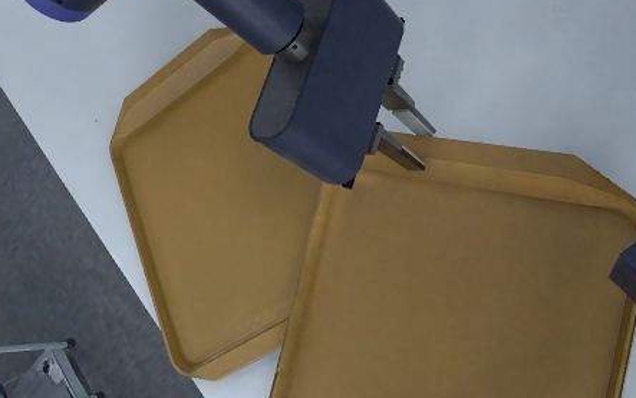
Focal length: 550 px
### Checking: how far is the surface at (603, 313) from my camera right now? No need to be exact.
roughly 45 cm

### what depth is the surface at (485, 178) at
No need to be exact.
roughly 50 cm

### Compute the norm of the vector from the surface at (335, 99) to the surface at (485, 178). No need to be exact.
roughly 18 cm

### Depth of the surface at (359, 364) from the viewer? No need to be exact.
roughly 54 cm

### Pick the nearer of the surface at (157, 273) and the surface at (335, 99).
the surface at (335, 99)

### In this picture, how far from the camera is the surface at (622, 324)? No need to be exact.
roughly 44 cm

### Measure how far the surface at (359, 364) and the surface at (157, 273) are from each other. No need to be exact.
roughly 35 cm

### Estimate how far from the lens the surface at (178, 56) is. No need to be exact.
roughly 78 cm

